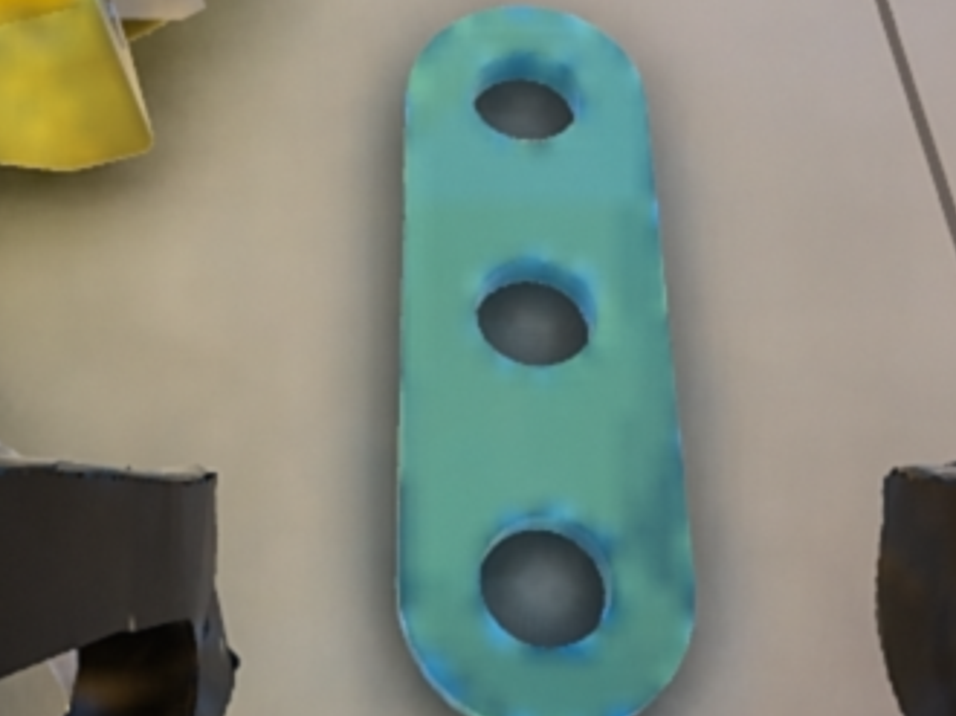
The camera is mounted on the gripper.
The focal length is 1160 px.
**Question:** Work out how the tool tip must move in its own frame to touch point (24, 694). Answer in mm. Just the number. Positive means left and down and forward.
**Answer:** [53, 36, 42]

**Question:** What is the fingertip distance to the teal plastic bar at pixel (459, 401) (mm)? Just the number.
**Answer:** 59

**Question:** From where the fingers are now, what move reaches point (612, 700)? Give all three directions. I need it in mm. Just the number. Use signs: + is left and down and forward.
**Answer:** [-13, 33, 36]

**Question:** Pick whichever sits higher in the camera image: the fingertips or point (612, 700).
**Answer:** the fingertips

